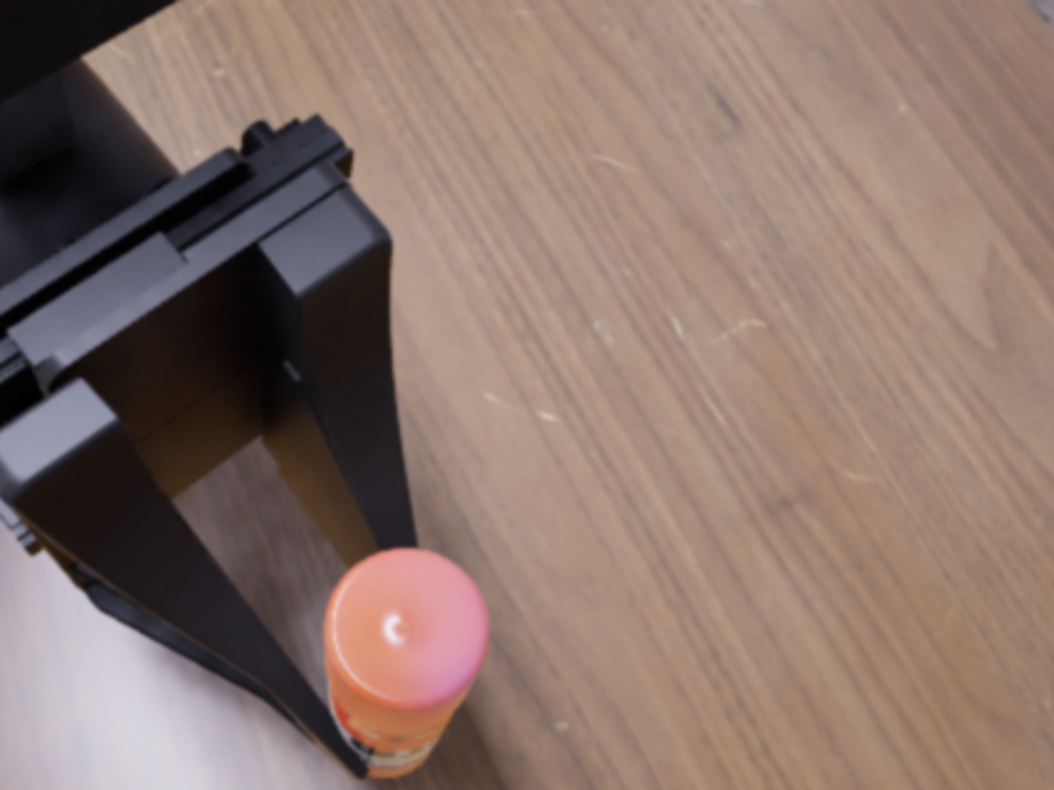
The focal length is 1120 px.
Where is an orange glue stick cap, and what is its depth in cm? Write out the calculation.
Location: (435, 630)
Endpoints: (326, 640), (488, 640)
Size in the image = 488 - 326 = 162 px
Physical size ≈ 2.6 cm
Distance from the camera = focal length × physical size / size in the image = 1120 × 2.6 / 162 = 18.0 cm
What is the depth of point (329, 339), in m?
0.195
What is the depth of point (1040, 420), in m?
0.349
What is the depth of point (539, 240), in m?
0.366
